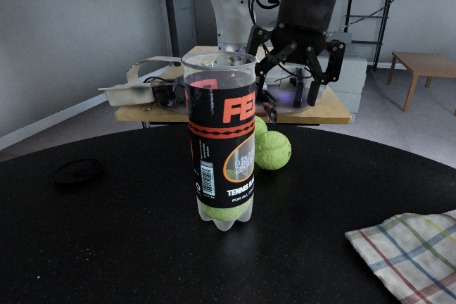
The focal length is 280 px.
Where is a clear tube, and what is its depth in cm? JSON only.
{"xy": [226, 152], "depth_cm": 30.2}
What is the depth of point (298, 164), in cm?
51.8
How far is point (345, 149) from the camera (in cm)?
57.0
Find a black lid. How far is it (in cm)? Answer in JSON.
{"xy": [76, 174], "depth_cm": 46.5}
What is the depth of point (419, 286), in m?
0.29
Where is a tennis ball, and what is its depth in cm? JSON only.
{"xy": [278, 154], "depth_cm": 46.1}
